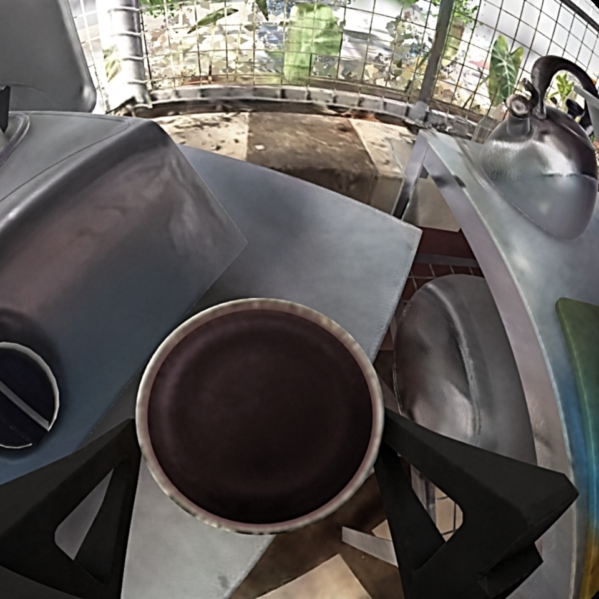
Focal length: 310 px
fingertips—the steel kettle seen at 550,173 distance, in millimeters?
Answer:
It's 381 mm.
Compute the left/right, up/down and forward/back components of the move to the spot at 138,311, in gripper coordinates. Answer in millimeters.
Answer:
You'd move 52 mm left, 29 mm up and 44 mm forward.
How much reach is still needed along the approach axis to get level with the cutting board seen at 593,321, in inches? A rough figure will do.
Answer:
Approx. 2 in.
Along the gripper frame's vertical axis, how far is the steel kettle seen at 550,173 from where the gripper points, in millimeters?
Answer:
Move the gripper 137 mm up.
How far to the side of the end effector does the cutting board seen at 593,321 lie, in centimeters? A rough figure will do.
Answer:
Around 32 cm right.
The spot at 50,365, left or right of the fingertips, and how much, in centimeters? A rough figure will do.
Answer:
8 cm left.
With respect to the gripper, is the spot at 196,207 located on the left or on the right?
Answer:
Pretty sure it's left.
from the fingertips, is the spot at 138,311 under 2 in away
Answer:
No
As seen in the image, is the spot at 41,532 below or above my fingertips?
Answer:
The spot at 41,532 appears below the fingertips in the image.
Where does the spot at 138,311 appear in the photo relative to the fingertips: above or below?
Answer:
In the photo, the spot at 138,311 is above the fingertips.
